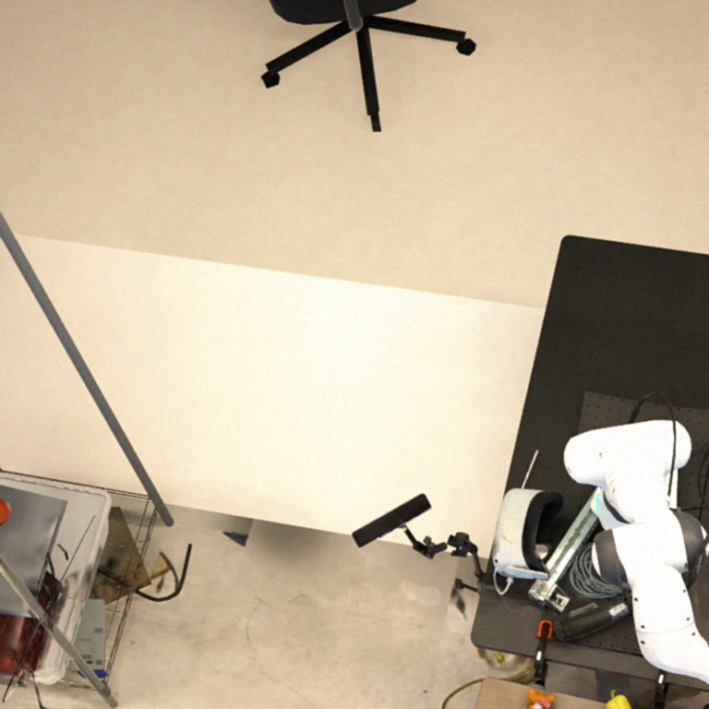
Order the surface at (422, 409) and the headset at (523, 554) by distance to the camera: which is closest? The nearer one is the headset at (523, 554).
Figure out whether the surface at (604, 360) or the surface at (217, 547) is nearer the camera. Going with the surface at (604, 360).
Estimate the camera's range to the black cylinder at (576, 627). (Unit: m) About 4.36 metres.
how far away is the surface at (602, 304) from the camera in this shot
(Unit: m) It's roughly 4.77 metres from the lens.
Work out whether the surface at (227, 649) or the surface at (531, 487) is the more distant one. The surface at (227, 649) is more distant.
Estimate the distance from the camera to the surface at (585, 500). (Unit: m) It's roughly 4.54 metres from the lens.
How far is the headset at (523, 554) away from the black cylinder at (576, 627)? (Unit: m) Approximately 0.19 metres.
